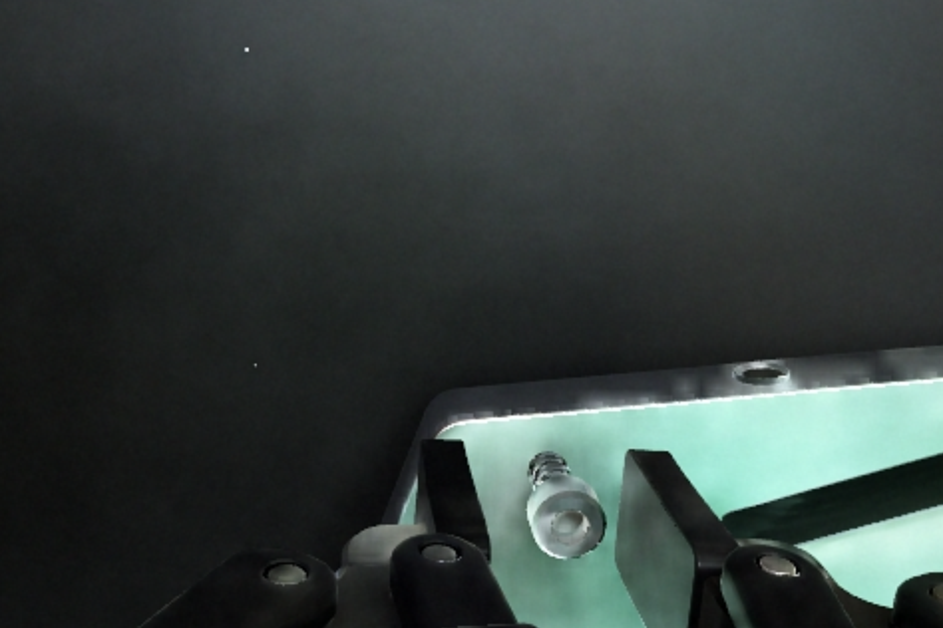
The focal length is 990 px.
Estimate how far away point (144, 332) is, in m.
0.205
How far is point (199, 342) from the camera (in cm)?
20.6
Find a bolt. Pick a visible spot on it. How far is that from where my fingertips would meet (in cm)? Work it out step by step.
Where the fingertips would meet: pixel (537, 496), depth ~ 16.7 cm
Bolt: pixel (562, 513), depth ~ 17.1 cm
Forward = object depth - fingertip depth = 17.1 - 16.7 = 0.4 cm
Right of the fingertips ~ 0.5 cm
Down from the fingertips ~ 0.4 cm
Straight-line distance = sqrt(forward**2 + right**2 + down**2) = sqrt(0.4**2 + 0.5**2 + 0.4**2) = 0.8 cm
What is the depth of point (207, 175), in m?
0.198
